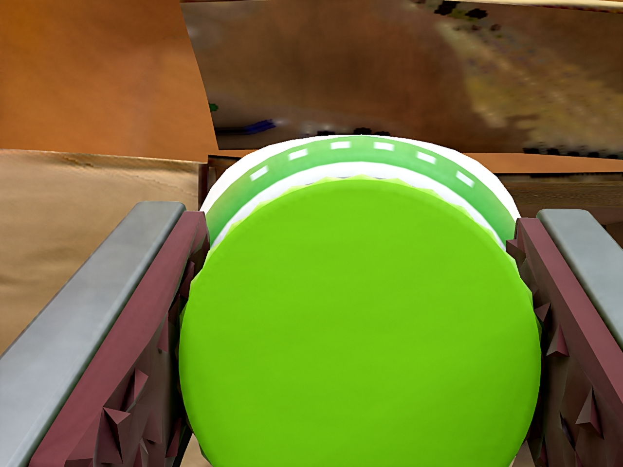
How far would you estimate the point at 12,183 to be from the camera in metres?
0.246

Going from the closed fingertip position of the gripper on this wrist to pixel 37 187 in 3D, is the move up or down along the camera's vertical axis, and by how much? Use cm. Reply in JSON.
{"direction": "up", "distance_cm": 2.1}

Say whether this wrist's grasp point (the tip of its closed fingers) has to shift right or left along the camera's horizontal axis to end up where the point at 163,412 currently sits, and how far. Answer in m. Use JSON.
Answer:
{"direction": "left", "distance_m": 0.017}

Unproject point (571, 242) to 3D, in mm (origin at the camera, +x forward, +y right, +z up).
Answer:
(65, 23, -1)

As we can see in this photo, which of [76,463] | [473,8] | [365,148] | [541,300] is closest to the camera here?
[76,463]

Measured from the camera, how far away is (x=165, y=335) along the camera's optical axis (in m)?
0.057

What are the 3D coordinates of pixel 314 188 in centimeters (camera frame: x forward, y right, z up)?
(5.9, 0.0, 0.4)

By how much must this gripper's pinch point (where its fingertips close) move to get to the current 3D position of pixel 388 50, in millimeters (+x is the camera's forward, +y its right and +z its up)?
(108, 15, 52)

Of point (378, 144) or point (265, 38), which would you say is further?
point (265, 38)

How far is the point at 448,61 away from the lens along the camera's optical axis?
186 mm

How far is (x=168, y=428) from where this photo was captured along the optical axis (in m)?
0.061

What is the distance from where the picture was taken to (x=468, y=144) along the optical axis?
232mm

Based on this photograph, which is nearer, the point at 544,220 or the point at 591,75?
the point at 544,220

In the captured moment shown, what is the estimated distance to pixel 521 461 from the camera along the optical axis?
0.741ft

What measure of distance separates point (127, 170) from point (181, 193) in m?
0.021

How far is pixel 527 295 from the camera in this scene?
5.8 centimetres

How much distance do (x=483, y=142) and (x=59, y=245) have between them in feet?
0.469

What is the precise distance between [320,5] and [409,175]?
94mm

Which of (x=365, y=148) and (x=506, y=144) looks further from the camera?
(x=506, y=144)

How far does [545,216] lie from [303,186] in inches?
1.04

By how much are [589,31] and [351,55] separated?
0.058 metres

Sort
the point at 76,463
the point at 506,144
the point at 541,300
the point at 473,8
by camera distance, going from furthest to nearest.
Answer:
the point at 506,144 > the point at 473,8 > the point at 541,300 > the point at 76,463

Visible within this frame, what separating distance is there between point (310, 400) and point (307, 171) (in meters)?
0.032

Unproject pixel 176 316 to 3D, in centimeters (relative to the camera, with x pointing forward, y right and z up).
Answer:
(6.1, -1.1, -0.7)

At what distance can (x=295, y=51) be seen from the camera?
18.6 cm

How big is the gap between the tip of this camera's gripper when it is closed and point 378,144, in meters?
0.022

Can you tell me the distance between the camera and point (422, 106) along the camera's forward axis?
20.9 cm
